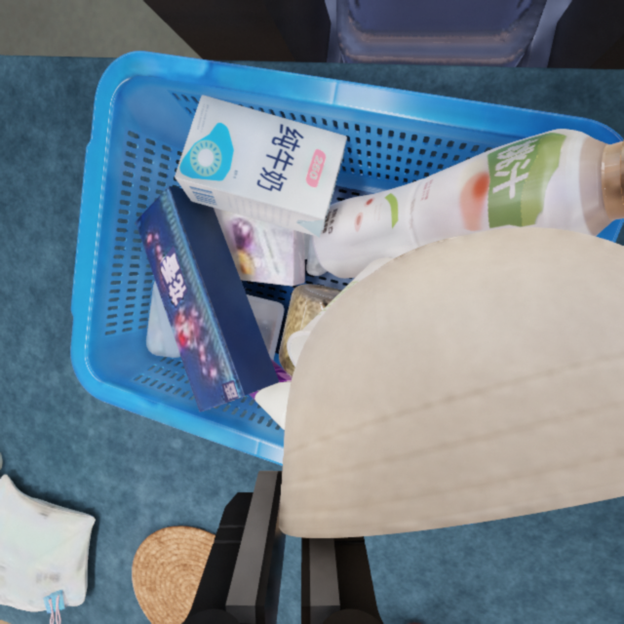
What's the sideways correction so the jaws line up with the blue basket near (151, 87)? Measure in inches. 4.4 inches left
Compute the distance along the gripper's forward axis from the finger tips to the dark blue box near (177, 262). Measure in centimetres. About 20.3 centimetres
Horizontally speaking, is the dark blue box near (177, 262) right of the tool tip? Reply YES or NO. NO
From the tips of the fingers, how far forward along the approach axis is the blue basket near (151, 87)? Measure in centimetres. About 21.8 centimetres
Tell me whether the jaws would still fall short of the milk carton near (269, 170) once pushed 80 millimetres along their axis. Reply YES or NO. YES
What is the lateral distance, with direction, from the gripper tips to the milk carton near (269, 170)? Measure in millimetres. 24 millimetres left
